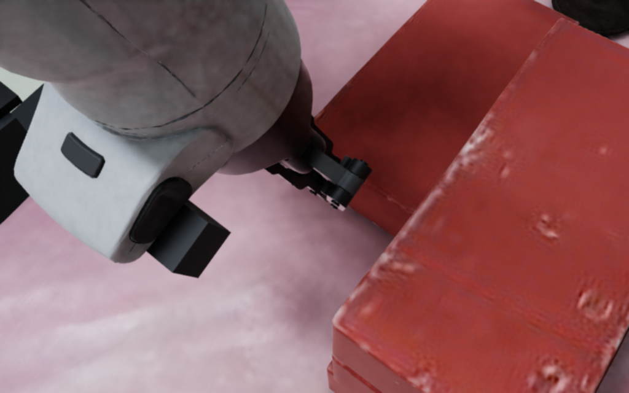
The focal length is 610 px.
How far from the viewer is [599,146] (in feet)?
1.07

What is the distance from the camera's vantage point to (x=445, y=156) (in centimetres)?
45.7

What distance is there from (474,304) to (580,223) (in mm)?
71

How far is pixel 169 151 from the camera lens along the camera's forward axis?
0.722ft

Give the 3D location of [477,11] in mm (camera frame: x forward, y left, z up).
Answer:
(528, -140, 160)

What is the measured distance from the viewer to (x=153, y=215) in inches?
9.40

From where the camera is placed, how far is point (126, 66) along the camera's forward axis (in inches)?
6.81

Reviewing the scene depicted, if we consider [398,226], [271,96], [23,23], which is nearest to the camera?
[23,23]

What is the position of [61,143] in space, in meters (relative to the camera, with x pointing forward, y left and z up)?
(0.240, 0.099, 0.021)

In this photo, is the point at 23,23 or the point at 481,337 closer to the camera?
the point at 23,23

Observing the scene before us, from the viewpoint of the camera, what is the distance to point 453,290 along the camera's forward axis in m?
0.29

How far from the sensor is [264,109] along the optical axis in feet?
0.78

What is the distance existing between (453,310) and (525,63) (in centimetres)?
16.0

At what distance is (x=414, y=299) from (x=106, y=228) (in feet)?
0.47

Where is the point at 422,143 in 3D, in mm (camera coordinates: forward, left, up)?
(463, -82, 40)

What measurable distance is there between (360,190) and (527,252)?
0.18m

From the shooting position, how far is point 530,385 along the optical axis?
0.879 feet

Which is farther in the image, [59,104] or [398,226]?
[398,226]

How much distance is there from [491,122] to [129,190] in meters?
0.20

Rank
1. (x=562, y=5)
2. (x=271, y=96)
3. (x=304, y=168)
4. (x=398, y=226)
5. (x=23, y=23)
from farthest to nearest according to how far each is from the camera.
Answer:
(x=562, y=5)
(x=398, y=226)
(x=304, y=168)
(x=271, y=96)
(x=23, y=23)

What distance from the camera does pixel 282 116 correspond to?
268 millimetres

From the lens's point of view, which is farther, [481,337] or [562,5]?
[562,5]

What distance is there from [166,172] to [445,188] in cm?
15.4
